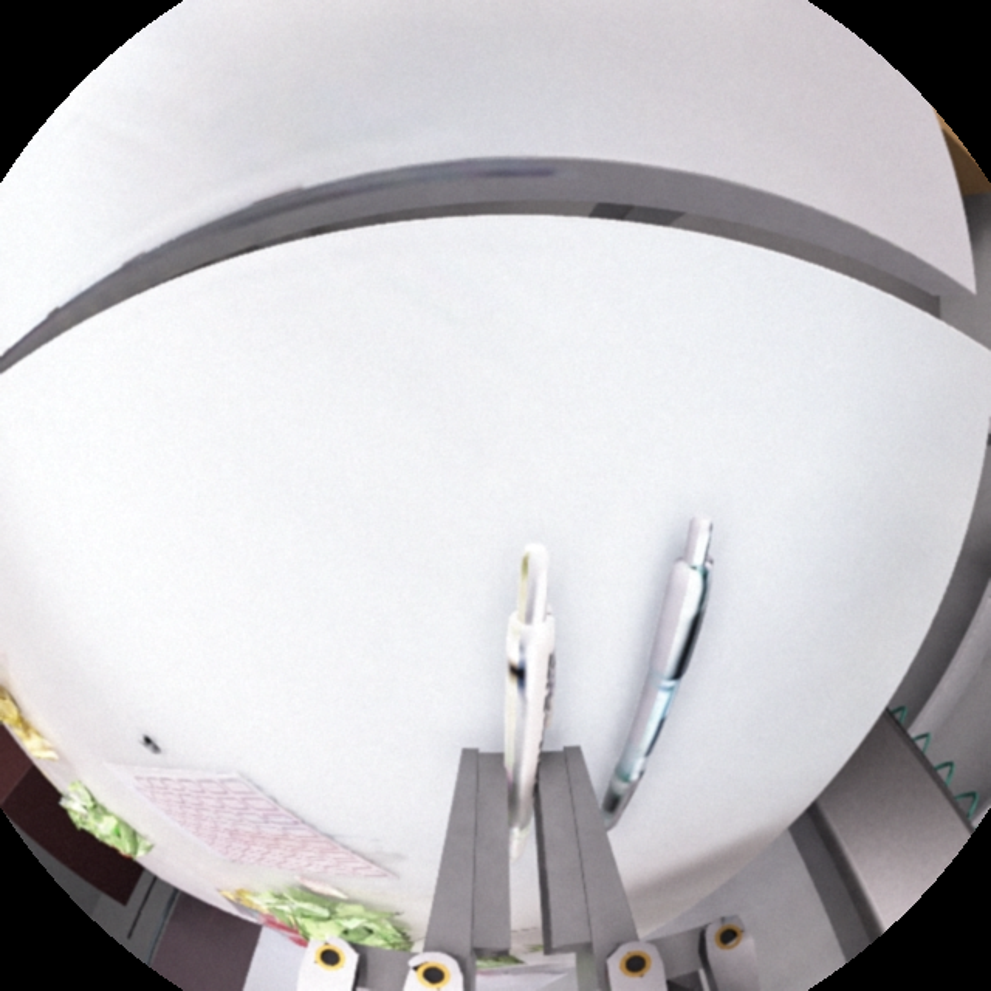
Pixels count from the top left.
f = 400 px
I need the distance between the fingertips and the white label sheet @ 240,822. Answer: About 18.7 centimetres
